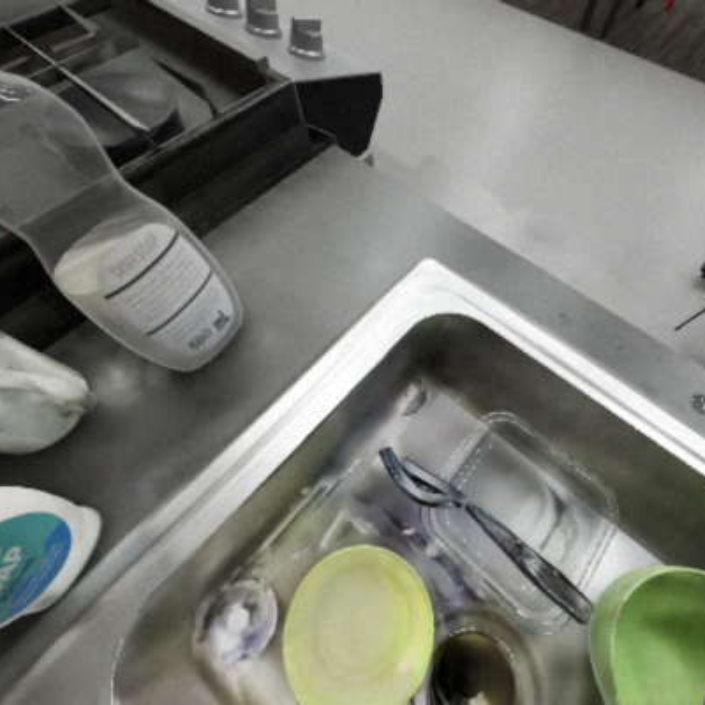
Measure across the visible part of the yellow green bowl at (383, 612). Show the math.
Real size ≈ 12.6 cm
Edge pixels: (285, 624), (433, 624)
Size in the image = 433 - 285 = 148 px
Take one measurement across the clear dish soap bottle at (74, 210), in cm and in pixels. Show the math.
Real size ≈ 5.8 cm
Edge pixels: (37, 253), (114, 166)
Size in the image = sqrt((114 - 37)^2 + (253 - 166)^2) = 116 px
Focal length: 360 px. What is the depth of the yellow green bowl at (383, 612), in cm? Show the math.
Depth = focal length * real size / size in the image = 360 * 12.6 / 148 = 30.6 cm
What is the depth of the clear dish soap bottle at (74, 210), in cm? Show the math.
Depth = focal length * real size / size in the image = 360 * 5.8 / 116 = 18.0 cm
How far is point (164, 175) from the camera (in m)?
0.303
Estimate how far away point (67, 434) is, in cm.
28.2
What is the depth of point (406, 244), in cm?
36.9
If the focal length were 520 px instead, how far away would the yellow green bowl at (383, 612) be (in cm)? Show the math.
Depth = focal length * real size / size in the image = 520 * 12.6 / 148 = 44.3 cm
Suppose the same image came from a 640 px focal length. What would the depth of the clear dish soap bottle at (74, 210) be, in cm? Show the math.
Depth = focal length * real size / size in the image = 640 * 5.8 / 116 = 32.0 cm
